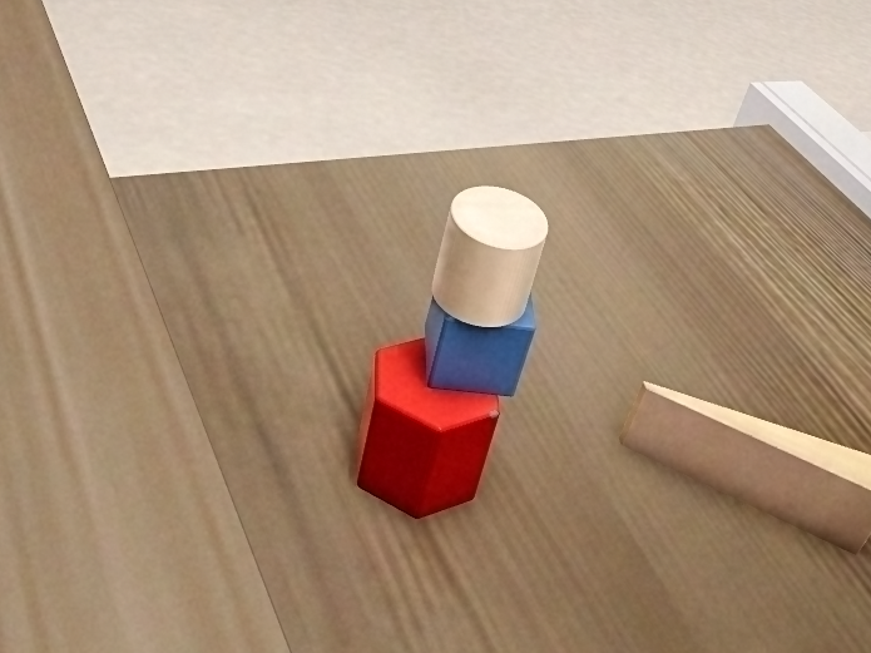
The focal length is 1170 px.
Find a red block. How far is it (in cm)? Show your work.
Location: (406, 448)
Endpoints: (363, 411), (488, 448)
Apparent span = √((488 − 363)² + (448 − 411)²) = 130 px
Real span ≈ 4.1 cm
Depth = focal length × real span ÷ apparent span = 1170 × 4.1 ÷ 130 = 36.9 cm
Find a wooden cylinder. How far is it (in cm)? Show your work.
Location: (494, 270)
Endpoints: (469, 323), (507, 189)
Apparent span = √((507 − 469)² + (323 − 189)²) = 139 px
Real span ≈ 4.1 cm
Depth = focal length × real span ÷ apparent span = 1170 × 4.1 ÷ 139 = 34.5 cm
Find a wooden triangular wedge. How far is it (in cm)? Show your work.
Location: (813, 499)
Endpoints: (741, 501), (775, 423)
Apparent span = √((775 − 741)² + (501 − 423)²) = 85 px
Real span ≈ 3.1 cm
Depth = focal length × real span ÷ apparent span = 1170 × 3.1 ÷ 85 = 42.7 cm
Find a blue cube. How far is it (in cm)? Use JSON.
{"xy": [494, 357], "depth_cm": 35.0}
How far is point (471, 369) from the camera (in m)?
0.352
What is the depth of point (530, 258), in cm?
32.7
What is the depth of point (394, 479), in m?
0.362
